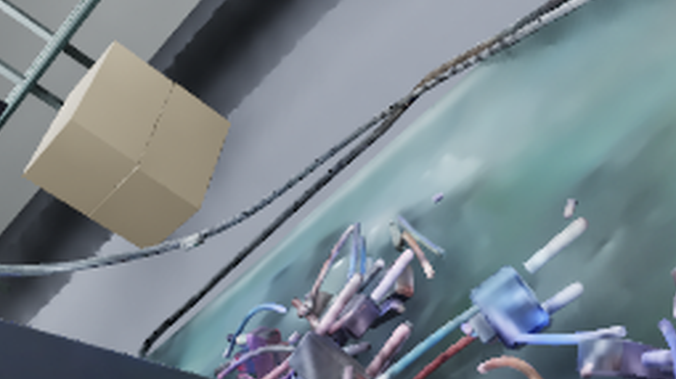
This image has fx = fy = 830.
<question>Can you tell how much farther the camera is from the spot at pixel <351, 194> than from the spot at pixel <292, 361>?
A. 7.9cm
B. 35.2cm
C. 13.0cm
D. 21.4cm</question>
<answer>C. 13.0cm</answer>
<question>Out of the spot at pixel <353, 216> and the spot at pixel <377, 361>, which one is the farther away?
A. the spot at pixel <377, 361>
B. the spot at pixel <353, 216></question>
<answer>B. the spot at pixel <353, 216></answer>
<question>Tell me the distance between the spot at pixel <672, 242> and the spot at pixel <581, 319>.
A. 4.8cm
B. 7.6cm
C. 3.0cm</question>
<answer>C. 3.0cm</answer>
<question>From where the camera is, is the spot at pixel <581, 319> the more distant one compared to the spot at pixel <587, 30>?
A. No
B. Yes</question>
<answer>A. No</answer>
